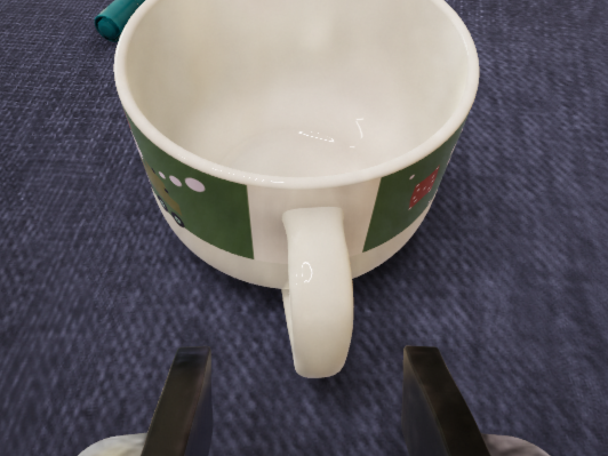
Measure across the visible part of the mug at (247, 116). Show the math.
Physical size ≈ 11.7 cm
Edge pixels: (117, 45), (426, 214)
Size in pixels = sqrt((426 - 117)^2 + (214 - 45)^2) = 352 px
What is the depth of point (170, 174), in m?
0.169
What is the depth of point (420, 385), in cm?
10.9
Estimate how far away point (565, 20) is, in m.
0.342
